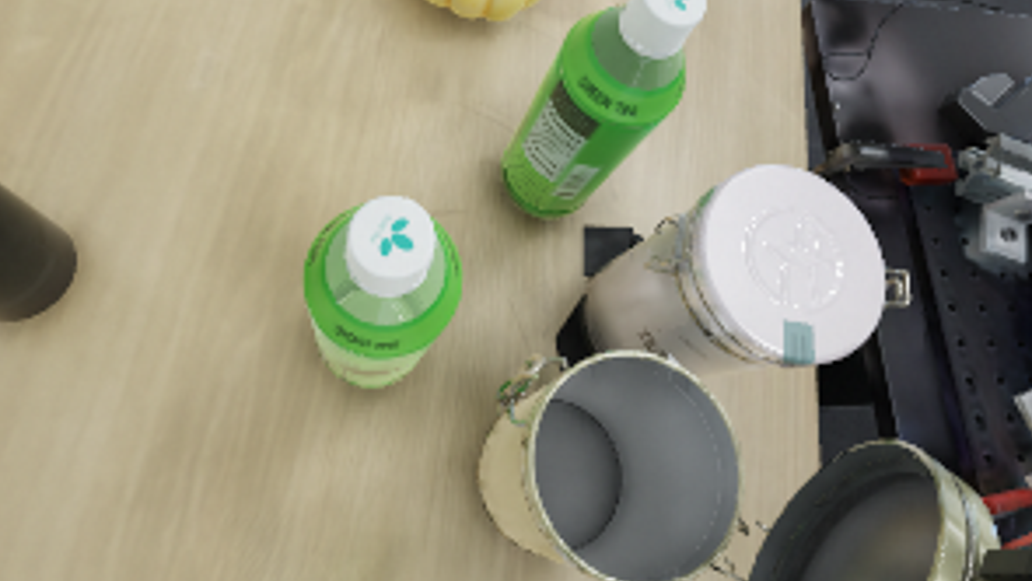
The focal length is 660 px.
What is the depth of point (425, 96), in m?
0.479
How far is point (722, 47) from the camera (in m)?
0.544
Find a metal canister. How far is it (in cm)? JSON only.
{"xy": [634, 491], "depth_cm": 37.9}
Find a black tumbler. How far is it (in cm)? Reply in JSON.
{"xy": [29, 260], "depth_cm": 34.0}
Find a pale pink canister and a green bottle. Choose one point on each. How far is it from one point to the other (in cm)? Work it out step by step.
Pale pink canister: at (813, 264), depth: about 29.6 cm
Green bottle: at (348, 320), depth: about 25.3 cm
Difference in the image plane: about 19.9 cm
Depth difference = 29.6 - 25.3 = 4.3 cm
Straight-line distance = sqrt(difference in the image plane^2 + depth difference^2) = sqrt(19.9^2 + 4.3^2) = 20.4 cm
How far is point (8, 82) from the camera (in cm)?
42.7
